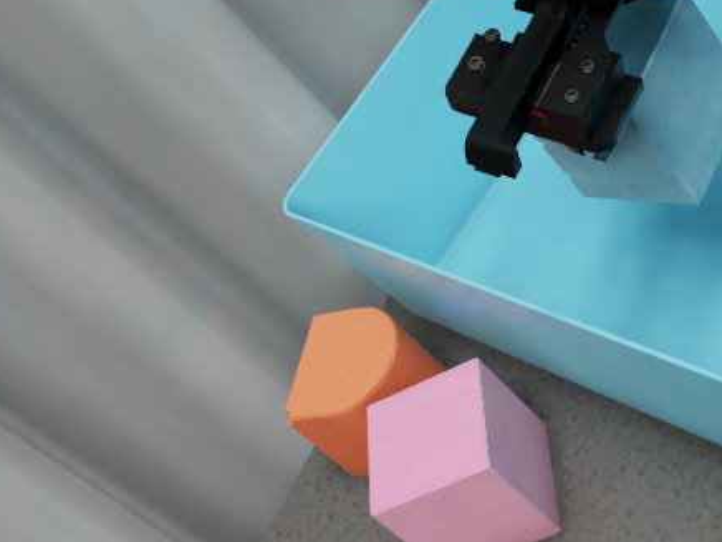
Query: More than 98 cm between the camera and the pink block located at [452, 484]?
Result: No.
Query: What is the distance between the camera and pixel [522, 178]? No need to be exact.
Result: Pixel [522, 178] sits about 69 cm away.
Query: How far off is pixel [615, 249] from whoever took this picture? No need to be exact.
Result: Around 63 cm.
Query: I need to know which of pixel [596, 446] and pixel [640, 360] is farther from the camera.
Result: Pixel [596, 446], it's more distant.
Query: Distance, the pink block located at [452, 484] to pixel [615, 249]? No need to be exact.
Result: Best guess: 15 cm.
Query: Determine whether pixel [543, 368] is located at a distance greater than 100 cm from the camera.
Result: No.
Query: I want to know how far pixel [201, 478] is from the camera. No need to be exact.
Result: Close to 67 cm.
